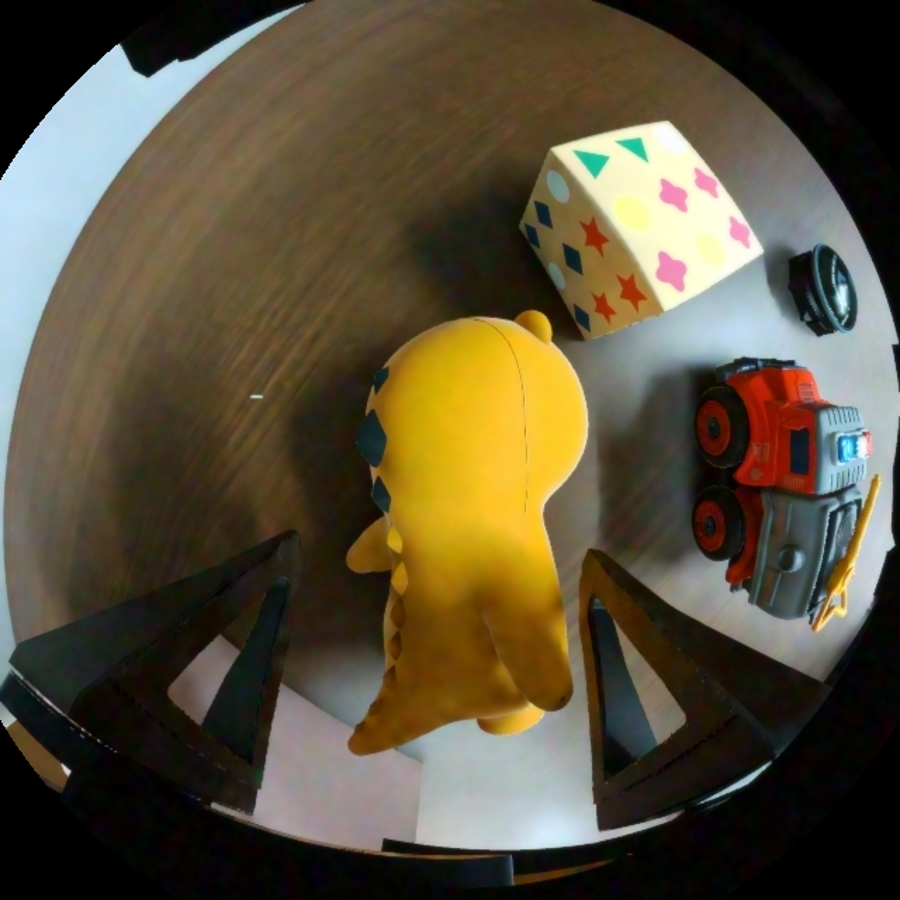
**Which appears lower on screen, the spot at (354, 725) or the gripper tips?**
The spot at (354, 725).

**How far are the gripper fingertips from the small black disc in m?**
0.231m.

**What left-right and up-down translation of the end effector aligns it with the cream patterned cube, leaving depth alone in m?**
Right 0.051m, up 0.091m.

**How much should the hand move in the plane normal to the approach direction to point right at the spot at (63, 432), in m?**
Left 0.260m, up 0.020m.

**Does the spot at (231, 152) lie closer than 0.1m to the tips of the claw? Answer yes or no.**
No.

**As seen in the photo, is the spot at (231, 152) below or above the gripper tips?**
Above.

